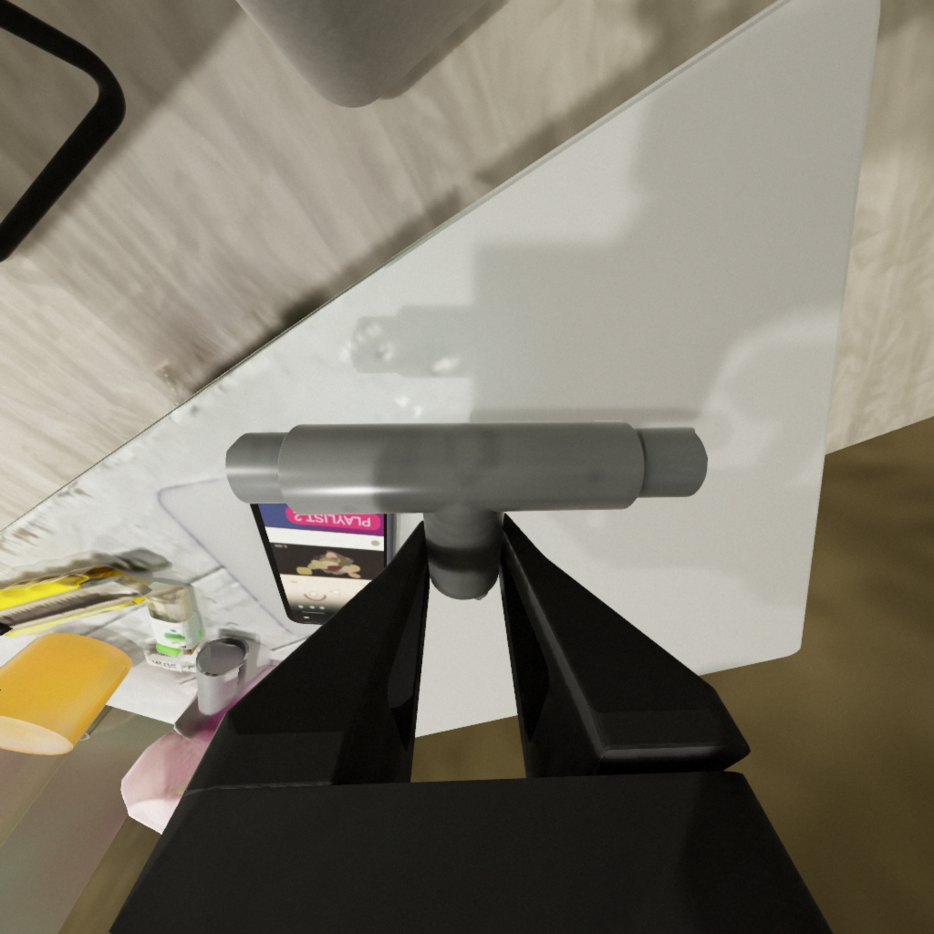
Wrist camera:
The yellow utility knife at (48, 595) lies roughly 262 millimetres from the fingertips.
